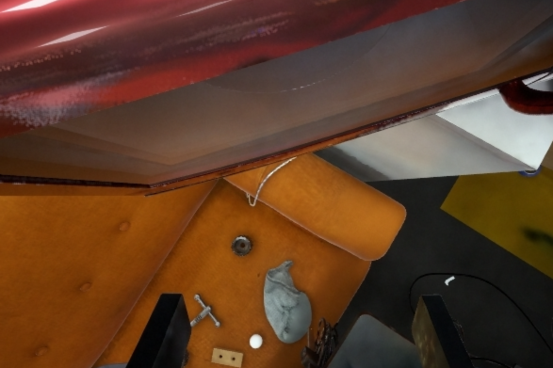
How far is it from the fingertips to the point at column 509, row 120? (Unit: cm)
32.0 cm
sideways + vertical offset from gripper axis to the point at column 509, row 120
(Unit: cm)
right 22.0 cm, down 1.5 cm
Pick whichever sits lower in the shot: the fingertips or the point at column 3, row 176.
the fingertips
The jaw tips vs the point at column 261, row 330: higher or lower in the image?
higher
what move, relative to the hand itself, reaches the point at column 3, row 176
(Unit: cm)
left 13.1 cm, up 3.4 cm, forward 2.8 cm
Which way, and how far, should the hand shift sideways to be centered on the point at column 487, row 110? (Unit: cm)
right 19.8 cm
